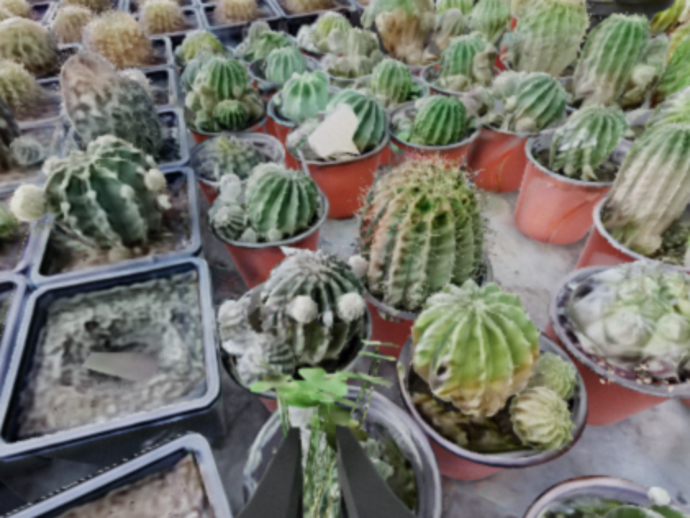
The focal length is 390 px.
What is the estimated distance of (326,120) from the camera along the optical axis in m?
0.429

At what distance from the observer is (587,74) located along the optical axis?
537 millimetres

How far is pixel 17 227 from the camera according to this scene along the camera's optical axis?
0.365 m

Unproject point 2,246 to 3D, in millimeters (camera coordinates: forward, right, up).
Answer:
(340, -320, 9)

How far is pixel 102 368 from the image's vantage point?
26.4cm

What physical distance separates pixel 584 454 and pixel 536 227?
26.1 cm

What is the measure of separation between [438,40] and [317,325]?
0.598 metres

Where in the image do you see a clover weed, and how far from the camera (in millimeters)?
(297, 395), 83 millimeters

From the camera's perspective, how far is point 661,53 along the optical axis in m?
0.520

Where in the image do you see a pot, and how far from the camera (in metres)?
[241,215], 0.371 metres

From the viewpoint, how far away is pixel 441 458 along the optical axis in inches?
10.53

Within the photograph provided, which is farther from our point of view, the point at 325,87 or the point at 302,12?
the point at 302,12

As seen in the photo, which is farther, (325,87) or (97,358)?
(325,87)

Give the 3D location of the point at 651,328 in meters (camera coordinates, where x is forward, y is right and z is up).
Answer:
(0.264, 0.197, -0.049)

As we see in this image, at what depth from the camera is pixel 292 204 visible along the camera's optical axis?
14.22 inches

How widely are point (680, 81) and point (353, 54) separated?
42.1 cm

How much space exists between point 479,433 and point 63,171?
1.191 ft

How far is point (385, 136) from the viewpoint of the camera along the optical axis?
0.491m

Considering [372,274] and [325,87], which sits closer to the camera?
[372,274]
